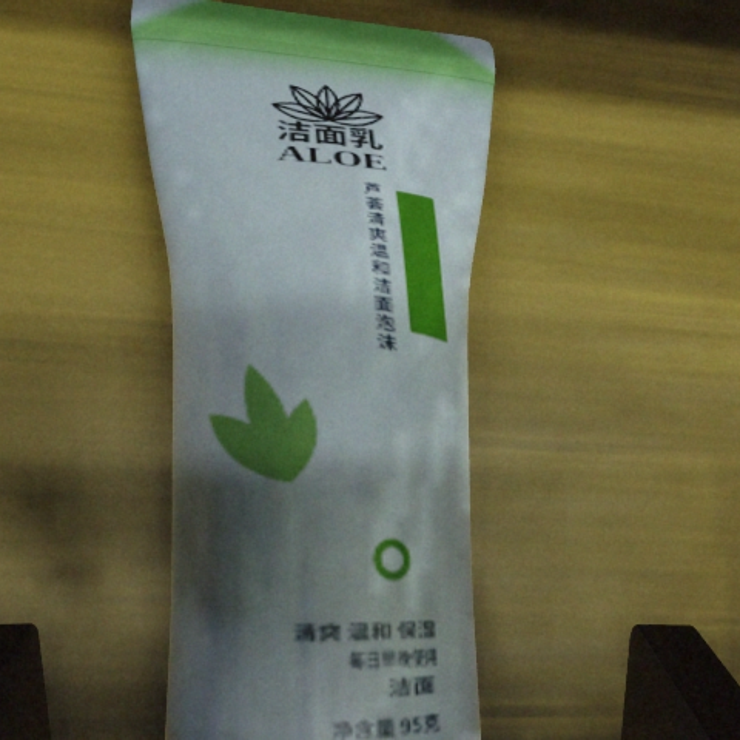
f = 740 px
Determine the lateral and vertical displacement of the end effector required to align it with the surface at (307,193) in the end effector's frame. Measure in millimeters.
The gripper should go 4 mm left and 59 mm up.
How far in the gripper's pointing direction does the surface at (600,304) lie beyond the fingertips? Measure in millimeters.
Approx. 55 mm.
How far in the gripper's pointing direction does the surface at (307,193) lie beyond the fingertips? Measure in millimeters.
Approx. 27 mm.
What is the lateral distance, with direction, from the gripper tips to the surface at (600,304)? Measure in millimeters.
I'd say 50 mm right.
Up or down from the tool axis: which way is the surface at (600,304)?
The gripper should go up.
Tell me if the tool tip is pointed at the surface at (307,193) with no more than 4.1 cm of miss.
No
